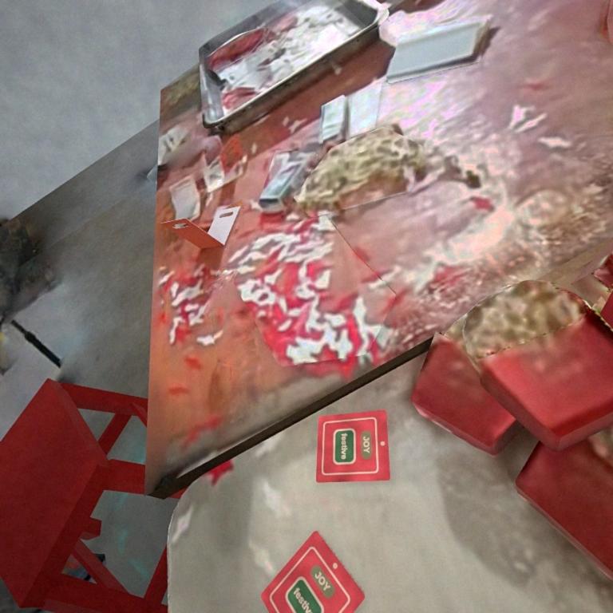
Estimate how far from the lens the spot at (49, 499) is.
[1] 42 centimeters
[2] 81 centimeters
2
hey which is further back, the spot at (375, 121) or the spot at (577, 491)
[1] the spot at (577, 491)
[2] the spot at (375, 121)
2
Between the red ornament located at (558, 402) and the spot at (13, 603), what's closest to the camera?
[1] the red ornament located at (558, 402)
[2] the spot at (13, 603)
1
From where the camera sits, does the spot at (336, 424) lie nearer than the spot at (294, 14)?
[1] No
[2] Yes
2
